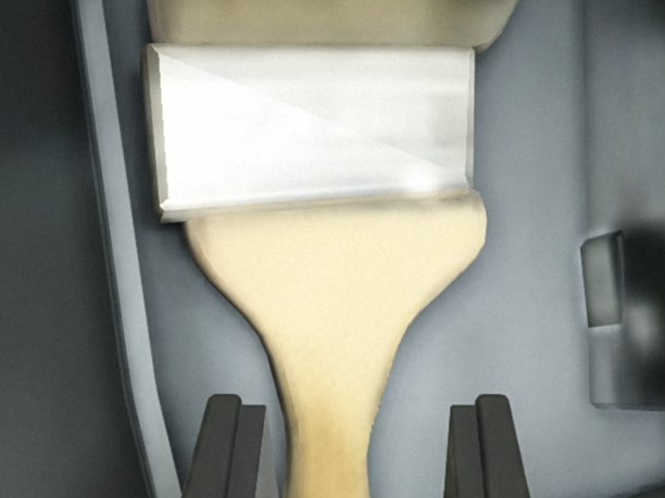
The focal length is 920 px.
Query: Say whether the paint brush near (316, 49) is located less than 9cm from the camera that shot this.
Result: No.
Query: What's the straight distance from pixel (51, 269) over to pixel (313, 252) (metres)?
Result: Around 0.048m.
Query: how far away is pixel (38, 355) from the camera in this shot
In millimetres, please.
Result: Around 171mm.
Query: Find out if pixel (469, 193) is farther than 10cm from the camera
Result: Yes.
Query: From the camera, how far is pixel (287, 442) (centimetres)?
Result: Around 17.7cm.
